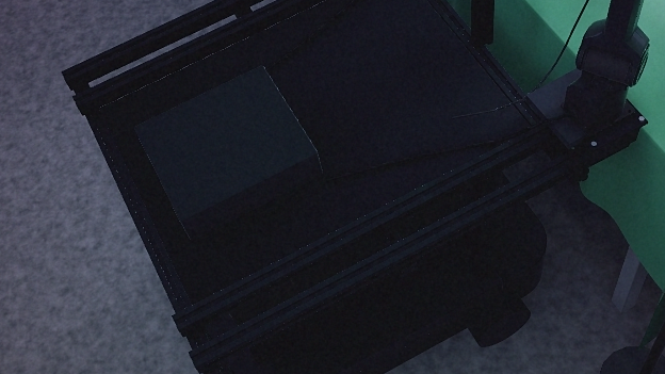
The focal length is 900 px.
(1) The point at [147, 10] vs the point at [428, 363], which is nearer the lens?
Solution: the point at [428, 363]
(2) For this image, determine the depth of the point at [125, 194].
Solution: approx. 5.3 feet
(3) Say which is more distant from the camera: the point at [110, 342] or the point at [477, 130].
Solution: the point at [110, 342]
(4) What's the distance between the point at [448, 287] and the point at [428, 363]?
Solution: approx. 0.9 feet
